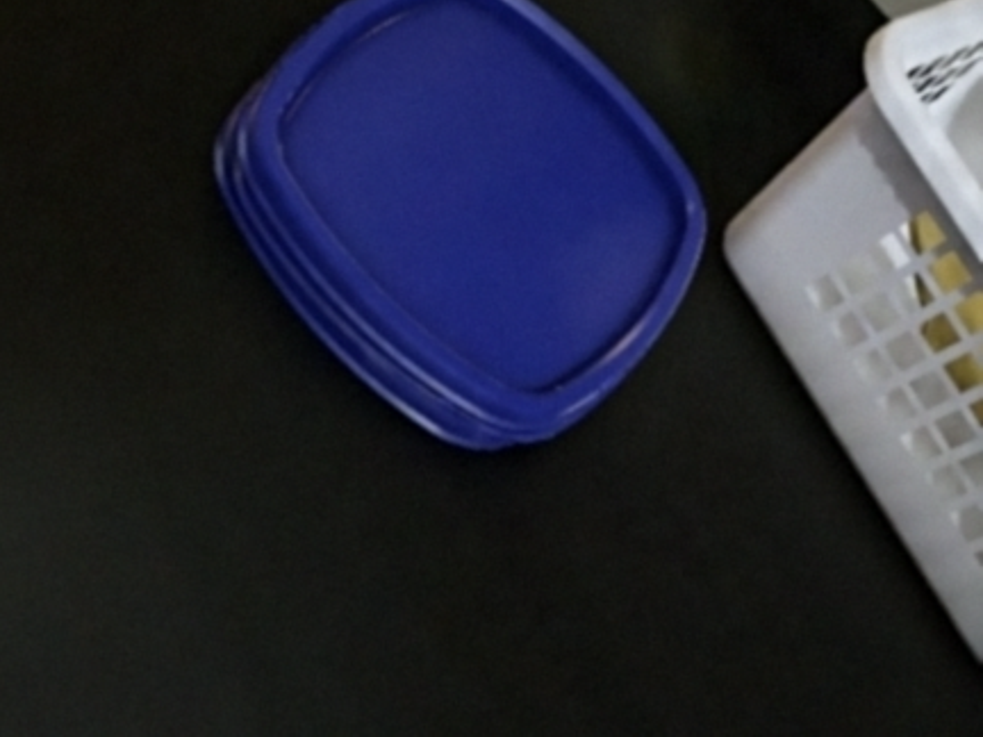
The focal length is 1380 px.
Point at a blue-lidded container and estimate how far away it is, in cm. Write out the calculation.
Pixel: (387, 167)
Edges: (298, 39), (630, 370)
Size in the image = sqrt((630 - 298)^2 + (370 - 39)^2) = 469 px
Actual size: about 17.2 cm
Distance = focal length * actual size / size in the image = 1380 * 17.2 / 469 = 50.6 cm
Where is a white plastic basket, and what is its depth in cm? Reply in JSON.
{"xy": [863, 194], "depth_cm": 53.1}
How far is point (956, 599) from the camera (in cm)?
55.7
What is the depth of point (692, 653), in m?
0.51
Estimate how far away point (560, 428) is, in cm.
50.9
